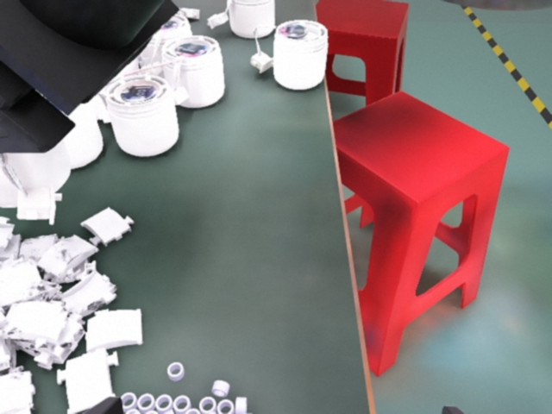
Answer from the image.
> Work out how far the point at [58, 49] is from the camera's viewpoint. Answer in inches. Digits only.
7.0
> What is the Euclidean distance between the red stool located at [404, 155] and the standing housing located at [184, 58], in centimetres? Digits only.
57.7
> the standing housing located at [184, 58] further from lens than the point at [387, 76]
No
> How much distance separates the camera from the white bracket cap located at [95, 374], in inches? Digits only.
9.7
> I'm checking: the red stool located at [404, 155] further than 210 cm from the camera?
No
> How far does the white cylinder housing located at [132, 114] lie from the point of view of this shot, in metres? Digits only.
0.365
